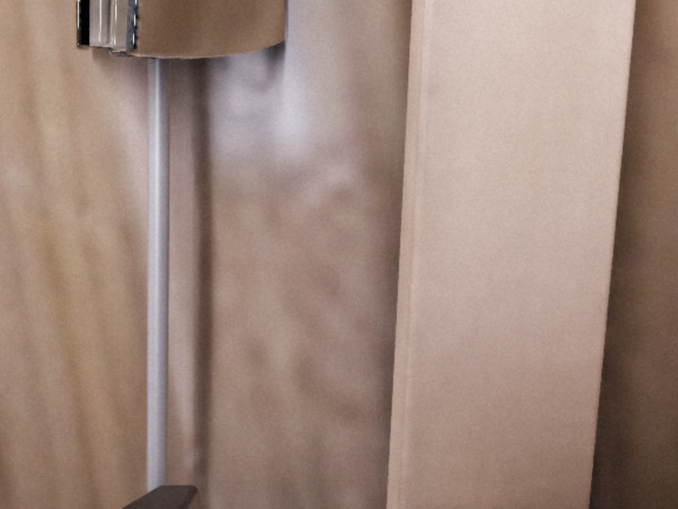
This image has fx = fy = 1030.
Query: Depth to point 24,478, please. I need it in centimeters.
Result: ~16.6 centimeters
Query: Would you say point 580,213 lies more than 34 centimeters from where the camera is?
Result: no
Query: Range to point 627,396? I need it in centimeters.
Result: ~16.1 centimeters
